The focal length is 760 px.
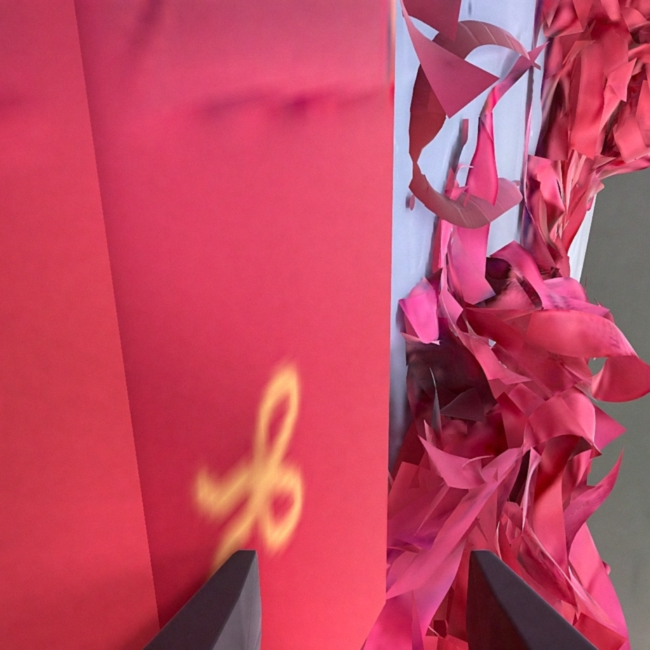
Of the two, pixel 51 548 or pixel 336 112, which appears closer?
pixel 51 548

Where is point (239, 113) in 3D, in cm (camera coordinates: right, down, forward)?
(-1.0, -2.6, 9.2)

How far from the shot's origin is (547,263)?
1.470ft

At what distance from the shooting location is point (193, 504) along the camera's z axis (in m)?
0.10

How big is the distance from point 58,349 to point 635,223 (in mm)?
1192

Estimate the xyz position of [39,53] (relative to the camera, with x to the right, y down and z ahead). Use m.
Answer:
(-0.023, -0.022, 0.062)

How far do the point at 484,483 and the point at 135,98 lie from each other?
217mm

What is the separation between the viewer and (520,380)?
302 millimetres

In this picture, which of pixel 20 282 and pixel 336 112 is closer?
pixel 20 282

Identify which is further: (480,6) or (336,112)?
(480,6)

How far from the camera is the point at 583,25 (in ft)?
1.52

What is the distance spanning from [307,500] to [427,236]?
0.591 ft

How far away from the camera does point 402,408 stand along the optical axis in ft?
0.98

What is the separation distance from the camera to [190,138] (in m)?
0.08

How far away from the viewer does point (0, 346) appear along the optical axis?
0.06m

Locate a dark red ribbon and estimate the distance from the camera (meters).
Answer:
[419,131], 0.257 meters

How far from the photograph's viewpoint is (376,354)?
0.15 meters
